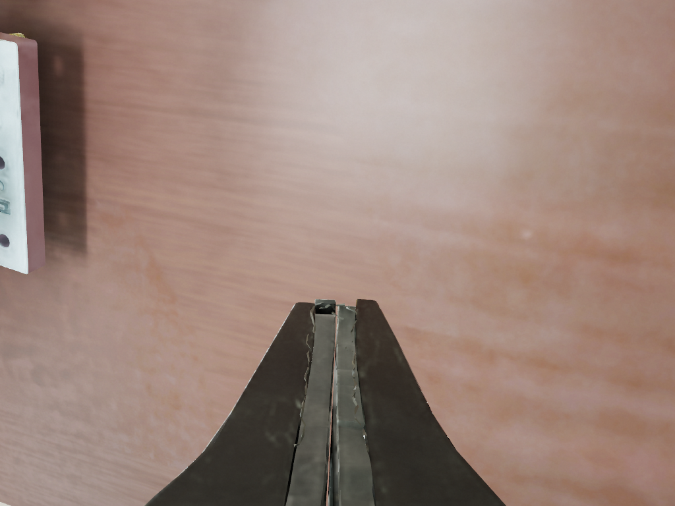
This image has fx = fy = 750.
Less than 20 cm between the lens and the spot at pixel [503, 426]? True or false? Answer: False
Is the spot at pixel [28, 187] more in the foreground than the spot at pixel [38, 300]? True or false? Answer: True
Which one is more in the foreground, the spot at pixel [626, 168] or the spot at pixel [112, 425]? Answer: Comparing the spot at pixel [626, 168] with the spot at pixel [112, 425], the nearer to the camera is the spot at pixel [626, 168].
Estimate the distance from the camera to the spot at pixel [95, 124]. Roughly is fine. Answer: From the look of it, the spot at pixel [95, 124] is 36 cm from the camera.
